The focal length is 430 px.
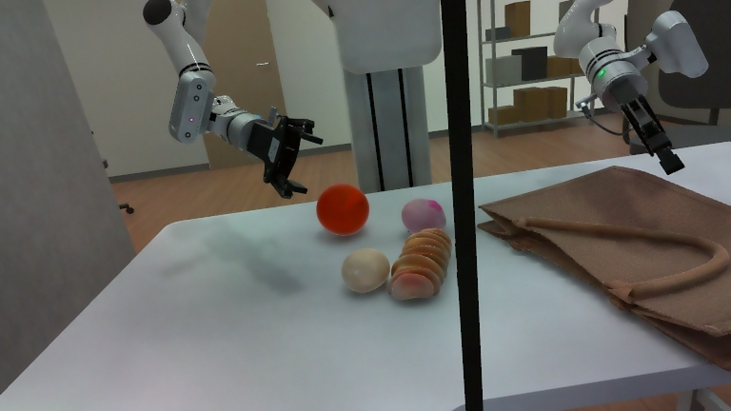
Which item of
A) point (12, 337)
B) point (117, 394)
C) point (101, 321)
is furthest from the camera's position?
point (12, 337)

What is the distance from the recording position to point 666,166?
0.491 m

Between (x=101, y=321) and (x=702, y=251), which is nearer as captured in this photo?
(x=702, y=251)

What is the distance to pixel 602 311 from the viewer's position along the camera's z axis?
17.15 inches

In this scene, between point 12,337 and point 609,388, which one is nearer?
point 609,388

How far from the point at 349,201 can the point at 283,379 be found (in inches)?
12.38

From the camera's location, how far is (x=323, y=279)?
573 mm

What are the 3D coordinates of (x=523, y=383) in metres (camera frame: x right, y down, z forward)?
(0.133, 0.149, 0.360)

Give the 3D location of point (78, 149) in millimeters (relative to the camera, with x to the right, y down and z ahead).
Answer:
(-831, -161, 1247)

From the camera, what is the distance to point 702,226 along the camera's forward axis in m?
0.531

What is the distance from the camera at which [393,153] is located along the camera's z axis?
109.1 cm

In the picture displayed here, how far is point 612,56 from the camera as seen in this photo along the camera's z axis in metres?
0.611

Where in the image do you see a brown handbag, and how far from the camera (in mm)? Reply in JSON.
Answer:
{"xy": [641, 256], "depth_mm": 498}

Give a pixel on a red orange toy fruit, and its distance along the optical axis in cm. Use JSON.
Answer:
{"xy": [345, 218], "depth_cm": 66.2}

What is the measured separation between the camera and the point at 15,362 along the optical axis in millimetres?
912

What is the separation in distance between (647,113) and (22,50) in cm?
135.5

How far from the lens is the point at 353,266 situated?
514 millimetres

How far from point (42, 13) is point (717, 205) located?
5.167 ft

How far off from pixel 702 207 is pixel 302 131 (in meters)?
0.526
